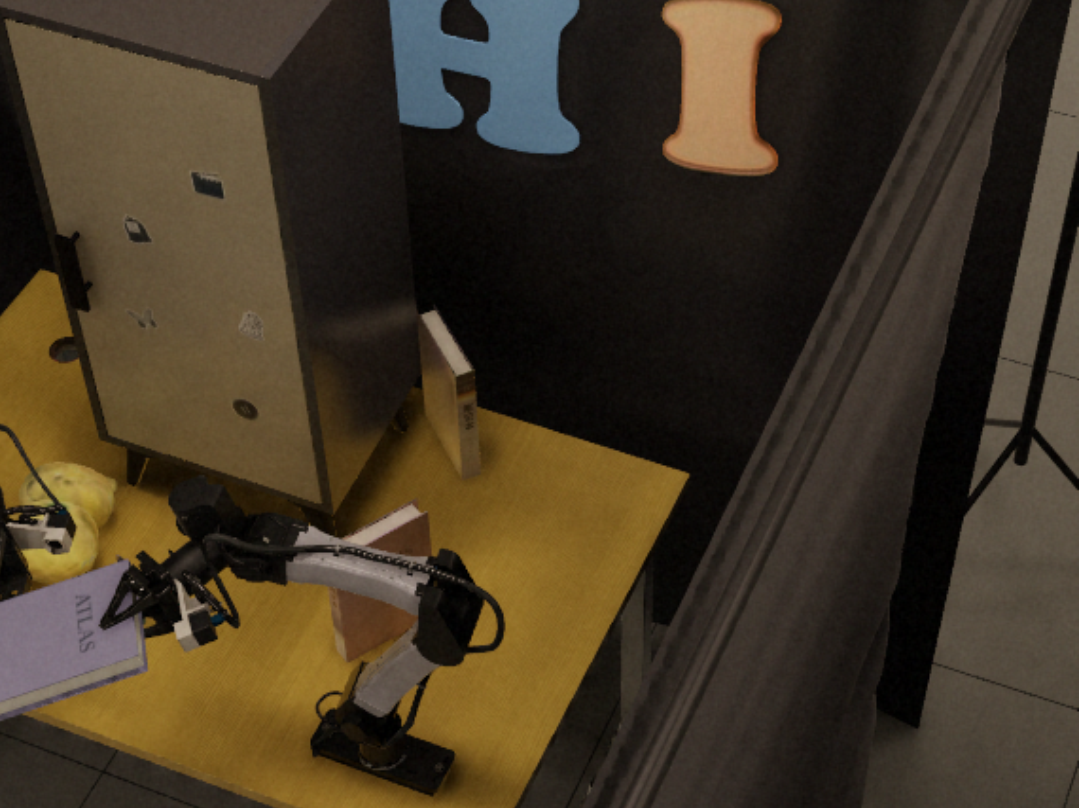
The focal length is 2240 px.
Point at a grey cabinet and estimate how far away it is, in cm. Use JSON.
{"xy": [131, 21], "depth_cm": 276.2}
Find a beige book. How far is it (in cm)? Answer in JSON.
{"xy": [440, 375], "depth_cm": 339.2}
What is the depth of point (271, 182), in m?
2.814
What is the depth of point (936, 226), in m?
2.631
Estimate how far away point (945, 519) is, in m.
3.692
